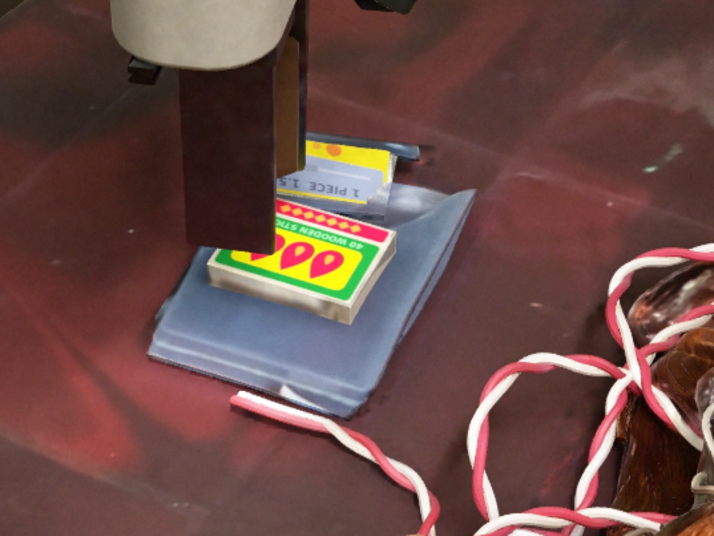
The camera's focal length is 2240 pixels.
Prompt: What is the true 3D distance from the yellow green matchbox located at (338,283) to the red white twisted cord located at (583,514)?
Response: 12.4 cm.

Prompt: Is pixel (154,47) set back farther from the camera than the translucent plastic sleeve located at (285,370)? Yes or no?
Response: No.

Prompt: I'd like the distance from the camera to the red white twisted cord located at (583,514).
Response: 62.3 cm.

Prompt: What's the z-distance of the yellow green matchbox located at (338,283) from the camera?
Response: 70.4 cm.

Prompt: Tell me how far it is between pixel (271,479) and pixel (591,101).
Response: 23.0 cm.

Prompt: Measure the straight-line distance from the translucent plastic sleeve located at (285,370) to pixel (154,47).
Response: 15.3 cm.

Prompt: What's the z-distance of pixel (537,17) from the camera?
Response: 86.7 cm.

Prompt: Tell me how far into the scene pixel (172,504) sits, measured from the camera.
Response: 65.3 cm.

